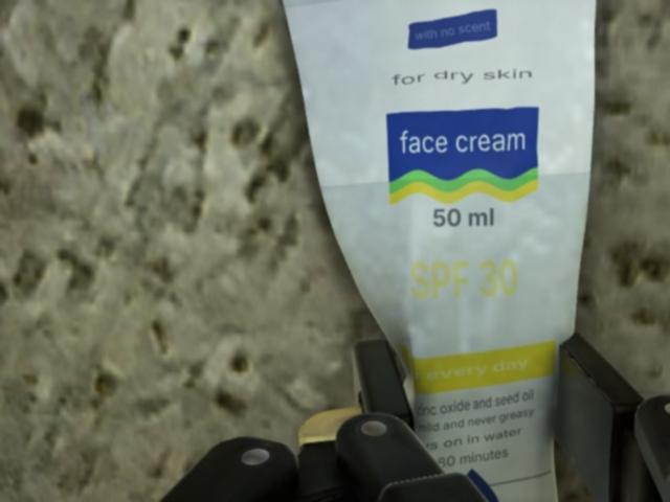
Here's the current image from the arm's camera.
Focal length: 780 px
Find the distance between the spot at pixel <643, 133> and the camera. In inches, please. The depth is 6.5 in.
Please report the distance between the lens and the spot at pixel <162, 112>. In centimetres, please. 18.1 cm or so.
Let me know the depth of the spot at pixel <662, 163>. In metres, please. 0.167 m, roughly.
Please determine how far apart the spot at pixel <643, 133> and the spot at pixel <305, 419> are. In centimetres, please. ~10.4 cm
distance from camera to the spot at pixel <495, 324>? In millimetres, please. Its depth is about 152 mm.
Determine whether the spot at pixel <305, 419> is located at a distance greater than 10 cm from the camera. yes
